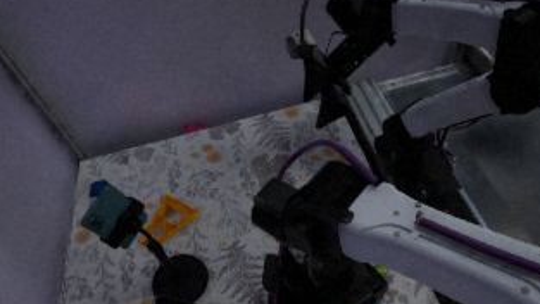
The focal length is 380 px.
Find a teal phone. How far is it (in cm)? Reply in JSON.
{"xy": [100, 218], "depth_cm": 55.5}
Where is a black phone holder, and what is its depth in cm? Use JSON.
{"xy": [192, 275], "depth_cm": 74.6}
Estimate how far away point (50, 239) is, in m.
0.833
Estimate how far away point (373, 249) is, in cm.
31.8
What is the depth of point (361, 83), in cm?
102.0
